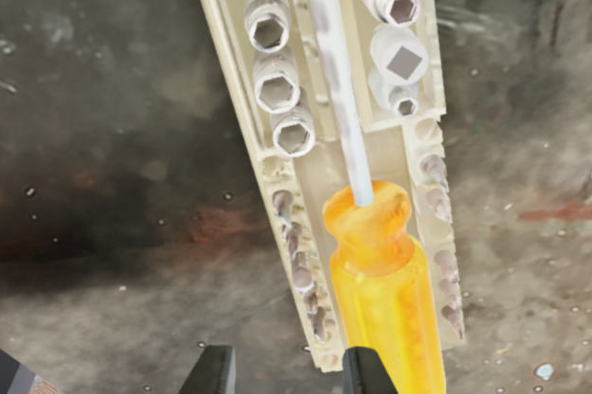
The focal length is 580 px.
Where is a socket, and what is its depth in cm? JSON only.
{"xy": [267, 17], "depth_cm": 13.4}
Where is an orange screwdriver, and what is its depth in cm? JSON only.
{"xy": [386, 281], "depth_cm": 16.7}
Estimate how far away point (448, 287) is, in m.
0.190
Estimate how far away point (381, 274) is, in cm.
16.7
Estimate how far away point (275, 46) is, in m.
0.137
